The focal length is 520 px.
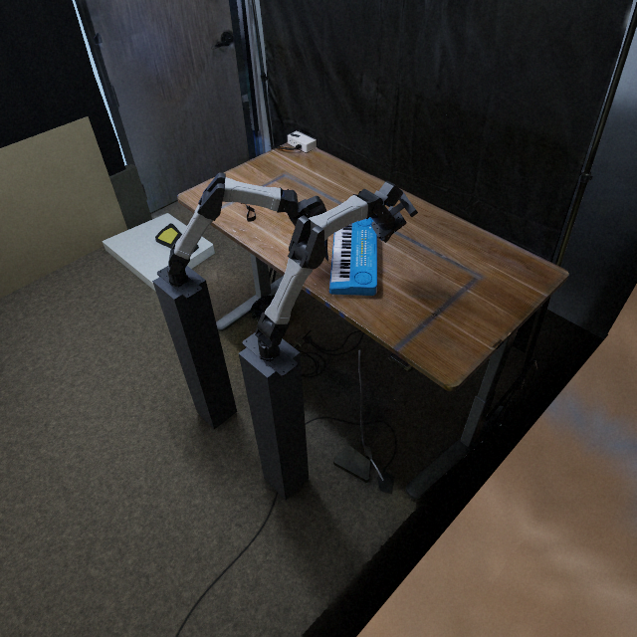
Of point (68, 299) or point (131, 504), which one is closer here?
point (131, 504)

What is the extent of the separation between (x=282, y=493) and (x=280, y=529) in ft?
0.464

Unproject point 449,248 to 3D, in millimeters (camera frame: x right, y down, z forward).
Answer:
(506, -271, 2008)

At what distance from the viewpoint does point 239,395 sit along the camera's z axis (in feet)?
8.558

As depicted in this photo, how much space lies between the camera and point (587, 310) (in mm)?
2793

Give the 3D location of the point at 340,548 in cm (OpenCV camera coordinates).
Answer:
(9.0, 92.5, 208.5)

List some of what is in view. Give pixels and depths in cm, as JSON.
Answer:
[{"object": "white power outlet box", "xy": [303, 141], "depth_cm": 251.2}]

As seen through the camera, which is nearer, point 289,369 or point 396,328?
point 289,369

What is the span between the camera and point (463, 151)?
2003mm

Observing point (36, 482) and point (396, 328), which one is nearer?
point (396, 328)

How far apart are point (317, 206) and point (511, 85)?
77.4 centimetres

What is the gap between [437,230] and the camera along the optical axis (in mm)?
2087

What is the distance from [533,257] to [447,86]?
2.333ft

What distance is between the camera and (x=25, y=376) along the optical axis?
2717 millimetres

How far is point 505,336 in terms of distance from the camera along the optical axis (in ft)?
5.547

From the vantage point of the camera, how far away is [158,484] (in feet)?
7.515

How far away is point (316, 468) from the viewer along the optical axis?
232.9 centimetres

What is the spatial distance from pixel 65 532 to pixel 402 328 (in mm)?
1636
